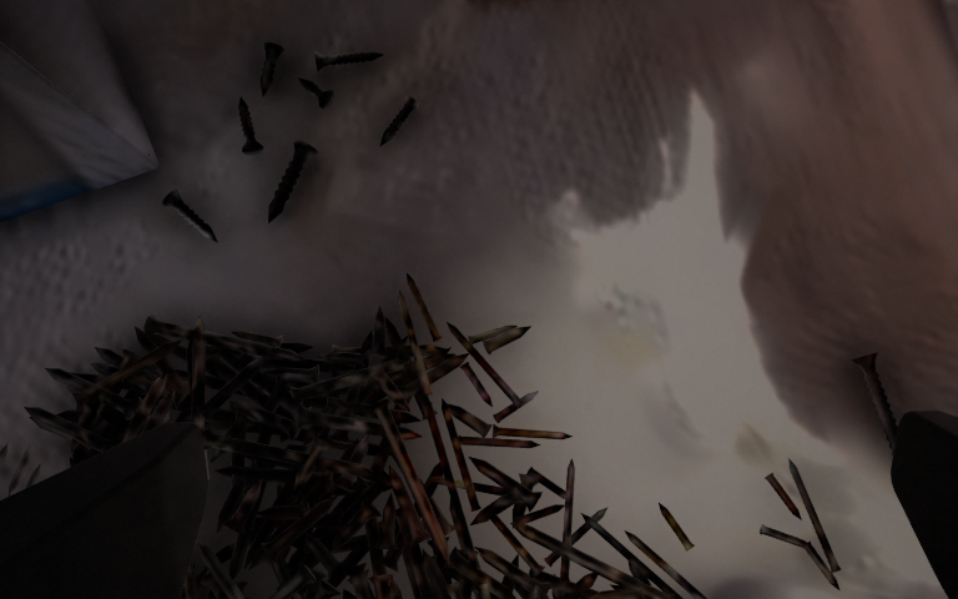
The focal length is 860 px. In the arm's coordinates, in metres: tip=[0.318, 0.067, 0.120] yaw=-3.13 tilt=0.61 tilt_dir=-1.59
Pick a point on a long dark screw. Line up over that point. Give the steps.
Long dark screw: pixel (877, 394)
Going straight down, the gripper lands at: (507, 493)
Offset right in the image ~ 0.086 m
Offset up in the image ~ 0.020 m
Image right, in the arm's axes = (cos(yaw), sin(yaw)) = (cos(-3.13), sin(-3.13)) = (-1.000, -0.012)
Image up, in the arm's axes = (-sin(yaw), cos(yaw)) = (0.012, -1.000)
Move = offset right * image right + offset up * image up = 0.086 * (-1.000, -0.012) + 0.020 * (0.012, -1.000) = (-0.086, -0.021) m
Goal = tip + move = (0.318, 0.067) + (-0.086, -0.021) = (0.232, 0.046) m
Length of the move = sqrt((-0.086)**2 + (-0.021)**2) = 0.089 m
Lined up to begin with (within 0.02 m)? 0.089 >= 0.02, so no
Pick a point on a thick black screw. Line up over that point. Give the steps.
Thick black screw: pixel (308, 152)
Going straight down, the gripper lands at: (507, 493)
Offset right in the image ~ -0.046 m
Offset up in the image ~ 0.082 m
Image right, in the arm's axes = (cos(yaw), sin(yaw)) = (cos(-3.13), sin(-3.13)) = (-1.000, -0.012)
Image up, in the arm's axes = (-sin(yaw), cos(yaw)) = (0.012, -1.000)
Move = offset right * image right + offset up * image up = -0.046 * (-1.000, -0.012) + 0.082 * (0.012, -1.000) = (0.047, -0.081) m
Goal = tip + move = (0.318, 0.067) + (0.047, -0.081) = (0.365, -0.014) m
Length of the move = sqrt(0.047**2 + (-0.081)**2) = 0.094 m
Lined up to begin with (within 0.02 m)? 0.094 >= 0.02, so no
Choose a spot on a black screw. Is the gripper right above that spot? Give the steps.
Black screw: pixel (182, 209)
Going straight down, the gripper lands at: (507, 493)
Offset right in the image ~ -0.076 m
Offset up in the image ~ 0.068 m
Image right, in the arm's axes = (cos(yaw), sin(yaw)) = (cos(-3.13), sin(-3.13)) = (-1.000, -0.012)
Image up, in the arm's axes = (-sin(yaw), cos(yaw)) = (0.012, -1.000)
Move = offset right * image right + offset up * image up = -0.076 * (-1.000, -0.012) + 0.068 * (0.012, -1.000) = (0.077, -0.067) m
Goal = tip + move = (0.318, 0.067) + (0.077, -0.067) = (0.395, 0.000) m
Length of the move = sqrt(0.077**2 + (-0.067)**2) = 0.102 m
Lined up (within 0.02 m)? 0.102 >= 0.02, so no
